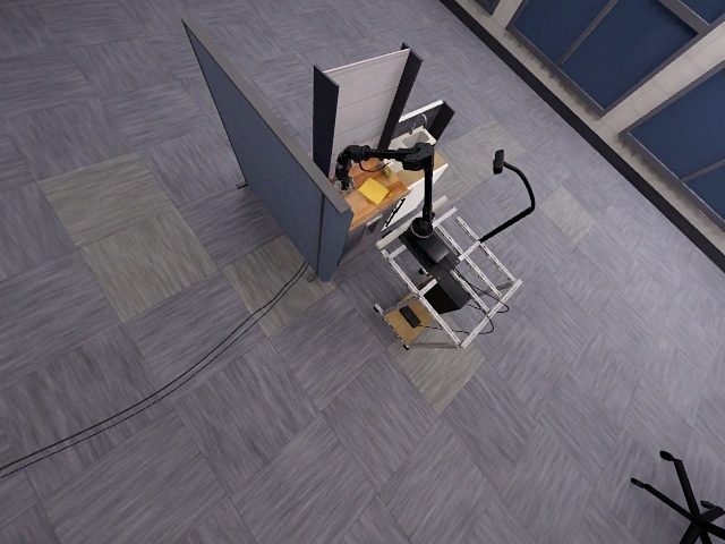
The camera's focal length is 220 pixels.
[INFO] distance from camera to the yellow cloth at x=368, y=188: 991 mm
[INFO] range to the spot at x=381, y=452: 1205 mm
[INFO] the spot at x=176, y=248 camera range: 1304 mm
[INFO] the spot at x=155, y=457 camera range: 1009 mm
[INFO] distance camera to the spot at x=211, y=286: 1282 mm
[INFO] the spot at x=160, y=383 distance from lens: 1095 mm
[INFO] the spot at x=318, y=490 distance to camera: 1098 mm
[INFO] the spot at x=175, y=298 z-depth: 1223 mm
